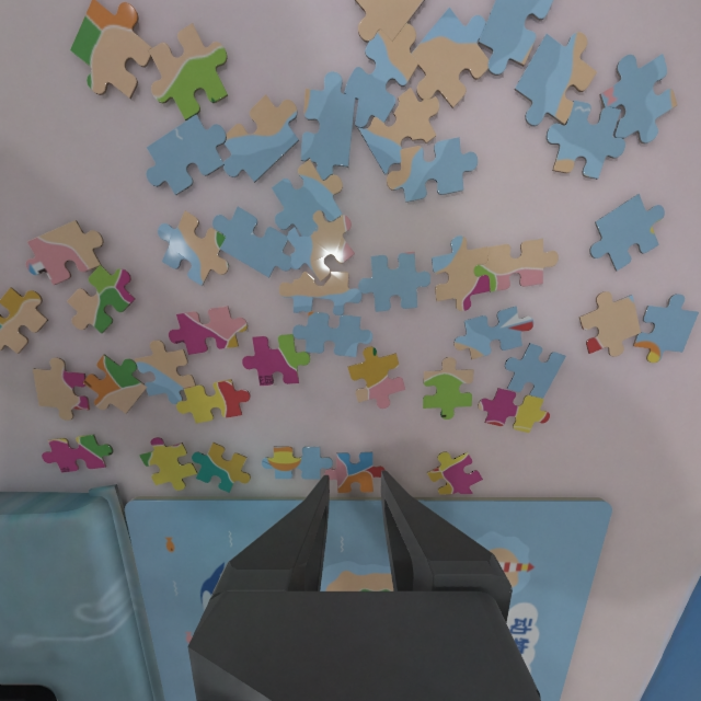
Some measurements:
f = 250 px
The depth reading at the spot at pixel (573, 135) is 4.4 inches.
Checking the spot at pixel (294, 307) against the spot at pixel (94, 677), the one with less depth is the spot at pixel (294, 307).
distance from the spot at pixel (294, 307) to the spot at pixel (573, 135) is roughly 6.0 inches
